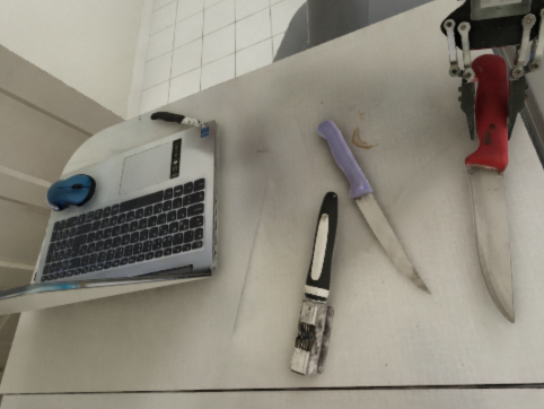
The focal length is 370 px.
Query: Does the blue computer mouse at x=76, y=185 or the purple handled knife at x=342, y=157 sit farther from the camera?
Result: The blue computer mouse.
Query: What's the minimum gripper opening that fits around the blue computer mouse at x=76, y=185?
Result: Roughly 55 mm.
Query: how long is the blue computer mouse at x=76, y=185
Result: Roughly 89 mm.
